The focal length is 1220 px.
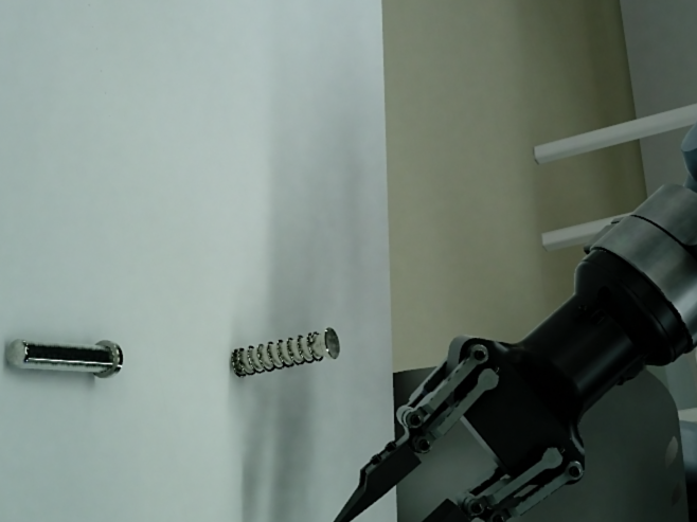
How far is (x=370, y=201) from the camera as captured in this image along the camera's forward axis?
2.940 feet

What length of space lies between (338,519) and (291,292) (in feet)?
0.578

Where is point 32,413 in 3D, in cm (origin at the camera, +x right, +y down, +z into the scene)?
(-13.0, 6.3, 50.1)

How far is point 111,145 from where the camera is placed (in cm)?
59.9

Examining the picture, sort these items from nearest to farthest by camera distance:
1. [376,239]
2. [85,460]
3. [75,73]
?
[85,460]
[75,73]
[376,239]

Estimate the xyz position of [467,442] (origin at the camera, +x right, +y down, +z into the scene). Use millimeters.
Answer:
(83, 126, 846)

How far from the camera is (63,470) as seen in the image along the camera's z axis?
0.511m

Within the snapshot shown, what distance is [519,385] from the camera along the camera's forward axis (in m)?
0.614

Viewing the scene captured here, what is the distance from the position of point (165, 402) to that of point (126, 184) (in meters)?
0.110

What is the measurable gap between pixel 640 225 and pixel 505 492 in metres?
0.152

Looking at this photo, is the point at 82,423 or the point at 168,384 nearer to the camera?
the point at 82,423

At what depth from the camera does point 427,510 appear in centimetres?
83.2

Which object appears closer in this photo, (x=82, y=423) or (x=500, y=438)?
(x=82, y=423)

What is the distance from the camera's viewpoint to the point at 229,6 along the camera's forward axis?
75.4 centimetres

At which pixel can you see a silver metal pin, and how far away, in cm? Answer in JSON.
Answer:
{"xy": [23, 356], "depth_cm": 49.0}

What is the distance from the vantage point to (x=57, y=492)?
1.656 feet

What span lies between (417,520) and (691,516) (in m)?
0.264

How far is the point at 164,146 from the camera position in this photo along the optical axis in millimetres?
645
